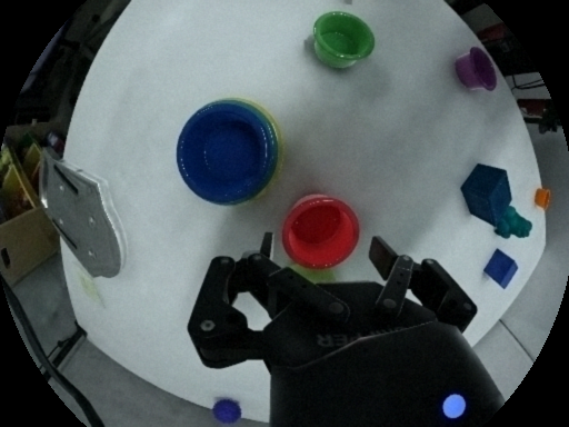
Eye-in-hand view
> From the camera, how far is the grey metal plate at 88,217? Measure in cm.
19.1 cm
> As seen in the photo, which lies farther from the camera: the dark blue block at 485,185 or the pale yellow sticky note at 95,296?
the pale yellow sticky note
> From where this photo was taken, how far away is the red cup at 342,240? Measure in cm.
18.9 cm
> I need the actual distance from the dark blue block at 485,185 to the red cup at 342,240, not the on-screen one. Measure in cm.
20.3 cm
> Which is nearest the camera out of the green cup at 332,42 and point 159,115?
the green cup at 332,42
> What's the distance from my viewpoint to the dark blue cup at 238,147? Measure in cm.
17.0 cm
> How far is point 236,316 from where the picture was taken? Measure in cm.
7.2 cm
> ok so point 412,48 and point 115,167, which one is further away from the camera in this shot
point 115,167
